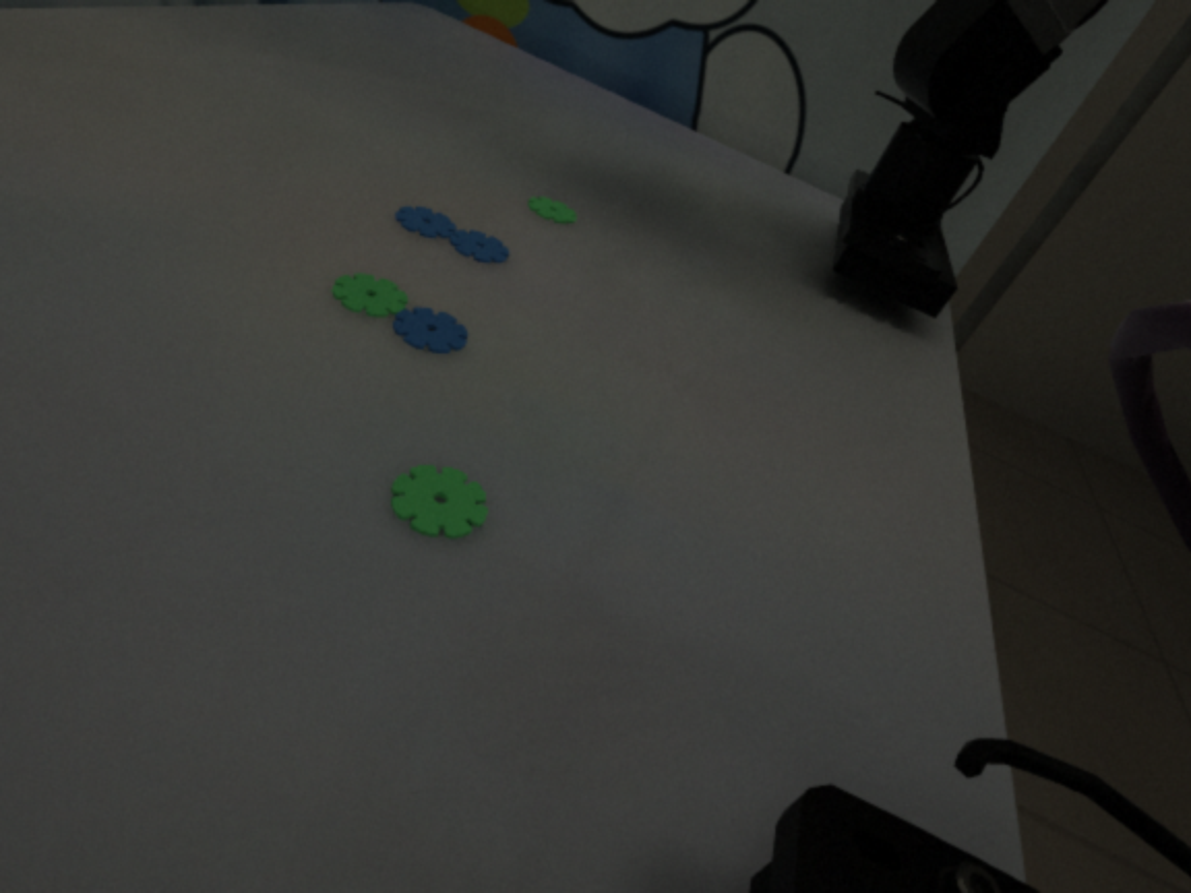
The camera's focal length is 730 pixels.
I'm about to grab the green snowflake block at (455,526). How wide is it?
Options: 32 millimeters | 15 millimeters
32 millimeters

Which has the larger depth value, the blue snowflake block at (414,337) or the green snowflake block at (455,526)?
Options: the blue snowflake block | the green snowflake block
the blue snowflake block

